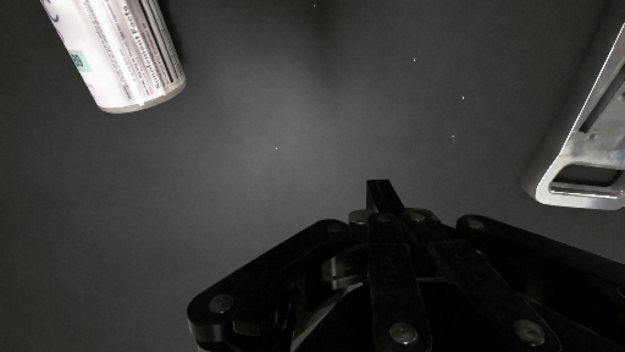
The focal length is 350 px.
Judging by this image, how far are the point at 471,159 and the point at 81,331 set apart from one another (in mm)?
404

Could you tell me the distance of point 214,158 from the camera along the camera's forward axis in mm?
265

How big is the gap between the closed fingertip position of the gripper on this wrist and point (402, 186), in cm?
15.1

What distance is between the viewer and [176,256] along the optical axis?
12.25 inches

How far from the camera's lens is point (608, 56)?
0.843 feet

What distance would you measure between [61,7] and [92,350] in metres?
0.343

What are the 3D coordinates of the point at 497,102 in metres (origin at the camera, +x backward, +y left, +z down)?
(-0.284, -0.150, -0.060)

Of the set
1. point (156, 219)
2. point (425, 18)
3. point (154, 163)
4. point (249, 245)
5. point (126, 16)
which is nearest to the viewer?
point (126, 16)

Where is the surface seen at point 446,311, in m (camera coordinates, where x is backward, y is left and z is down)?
(-0.086, -0.033, 0.033)

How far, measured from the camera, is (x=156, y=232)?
293 mm

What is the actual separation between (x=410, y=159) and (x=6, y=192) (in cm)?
30.7

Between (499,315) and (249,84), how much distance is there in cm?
20.6

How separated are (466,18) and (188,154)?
0.219m

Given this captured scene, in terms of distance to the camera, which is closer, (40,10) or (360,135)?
(40,10)

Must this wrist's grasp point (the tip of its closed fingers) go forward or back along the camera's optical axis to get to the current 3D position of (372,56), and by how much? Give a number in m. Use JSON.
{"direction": "forward", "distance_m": 0.073}

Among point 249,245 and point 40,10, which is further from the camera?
point 249,245

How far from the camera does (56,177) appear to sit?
0.251m

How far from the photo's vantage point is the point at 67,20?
16.0 cm

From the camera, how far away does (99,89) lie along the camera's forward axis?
0.180 meters

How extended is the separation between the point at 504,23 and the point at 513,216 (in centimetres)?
20.4

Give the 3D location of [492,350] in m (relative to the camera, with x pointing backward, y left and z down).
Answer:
(-0.075, -0.038, 0.037)

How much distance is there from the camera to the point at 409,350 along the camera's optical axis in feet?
0.222

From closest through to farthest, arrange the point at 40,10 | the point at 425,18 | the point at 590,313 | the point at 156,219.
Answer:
the point at 590,313
the point at 40,10
the point at 425,18
the point at 156,219

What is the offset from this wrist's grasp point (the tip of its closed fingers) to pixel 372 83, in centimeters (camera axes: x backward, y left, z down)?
(-8.4, -1.3, -7.8)

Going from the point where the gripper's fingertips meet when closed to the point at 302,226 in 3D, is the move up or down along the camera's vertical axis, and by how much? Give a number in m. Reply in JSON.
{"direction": "down", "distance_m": 0.036}

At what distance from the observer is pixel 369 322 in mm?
83

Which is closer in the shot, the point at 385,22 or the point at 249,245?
the point at 385,22
